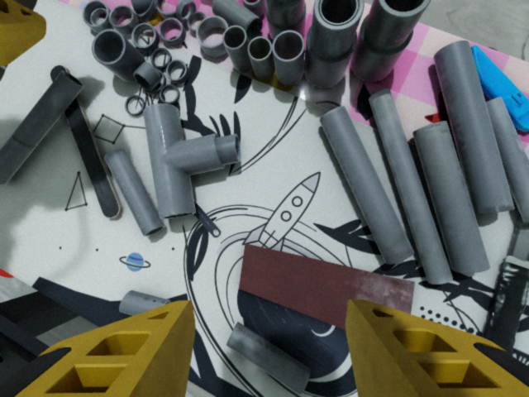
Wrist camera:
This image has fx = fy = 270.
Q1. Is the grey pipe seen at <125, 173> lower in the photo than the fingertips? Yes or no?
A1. no

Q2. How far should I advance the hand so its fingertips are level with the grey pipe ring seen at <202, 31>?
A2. 25.4 cm

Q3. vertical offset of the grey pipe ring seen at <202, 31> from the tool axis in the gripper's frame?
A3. up: 11.4 cm

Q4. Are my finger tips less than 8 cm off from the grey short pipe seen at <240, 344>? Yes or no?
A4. no

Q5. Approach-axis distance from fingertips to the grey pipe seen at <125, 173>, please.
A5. 18.2 cm

